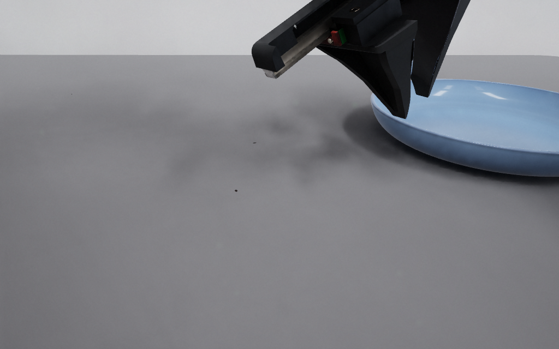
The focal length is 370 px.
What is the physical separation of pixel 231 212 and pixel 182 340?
0.086 m

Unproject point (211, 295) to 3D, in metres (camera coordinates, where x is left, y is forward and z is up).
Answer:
(0.028, 0.155, -0.050)

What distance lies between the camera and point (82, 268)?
0.169m

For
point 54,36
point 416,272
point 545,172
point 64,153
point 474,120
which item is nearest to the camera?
point 416,272

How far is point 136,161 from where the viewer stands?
271mm

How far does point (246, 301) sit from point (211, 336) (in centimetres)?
2.1

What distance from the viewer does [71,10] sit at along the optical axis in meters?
0.635

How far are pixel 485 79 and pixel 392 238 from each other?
1.442 feet

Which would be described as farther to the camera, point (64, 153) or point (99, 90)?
point (99, 90)

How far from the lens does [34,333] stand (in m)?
0.137

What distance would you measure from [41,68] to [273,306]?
575 millimetres

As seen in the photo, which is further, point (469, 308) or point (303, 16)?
point (303, 16)

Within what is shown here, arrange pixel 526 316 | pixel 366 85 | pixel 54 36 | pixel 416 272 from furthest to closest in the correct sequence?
pixel 54 36 → pixel 366 85 → pixel 416 272 → pixel 526 316

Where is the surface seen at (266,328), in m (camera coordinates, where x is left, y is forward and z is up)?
(0.005, 0.141, -0.058)

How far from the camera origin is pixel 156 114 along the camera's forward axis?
1.210 feet

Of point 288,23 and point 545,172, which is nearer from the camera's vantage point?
point 288,23

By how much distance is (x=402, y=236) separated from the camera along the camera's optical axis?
194mm

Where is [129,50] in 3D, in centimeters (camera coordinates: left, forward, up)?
(26.9, 67.1, 22.2)

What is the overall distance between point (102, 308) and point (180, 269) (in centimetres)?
3.4

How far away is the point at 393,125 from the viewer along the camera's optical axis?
0.280m

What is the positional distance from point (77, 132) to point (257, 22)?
0.439 m

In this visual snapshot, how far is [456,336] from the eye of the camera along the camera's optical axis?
0.139 m

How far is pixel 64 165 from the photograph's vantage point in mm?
263
